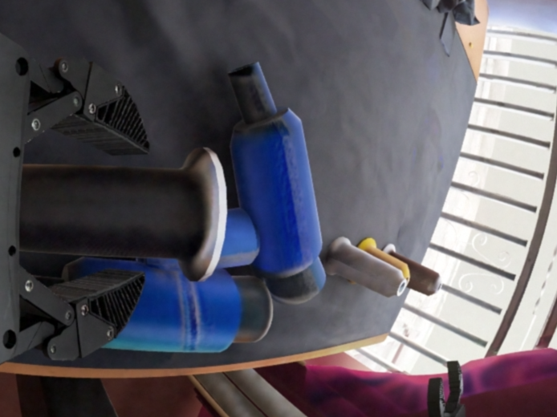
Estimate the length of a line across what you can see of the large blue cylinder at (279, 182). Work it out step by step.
Real size ≈ 6.8 cm
Opposite edges: (236, 189), (311, 177)
Size in pixels = √((311 − 236)² + (189 − 177)²) = 76 px
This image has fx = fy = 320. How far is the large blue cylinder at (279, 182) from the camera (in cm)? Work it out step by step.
Depth = focal length × real size / size in pixels = 320 × 6.8 / 76 = 28.6 cm
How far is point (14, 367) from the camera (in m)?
0.21
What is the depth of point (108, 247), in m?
0.15
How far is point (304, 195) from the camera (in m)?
0.28
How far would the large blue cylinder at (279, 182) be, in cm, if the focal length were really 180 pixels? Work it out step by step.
Depth = focal length × real size / size in pixels = 180 × 6.8 / 76 = 16.1 cm
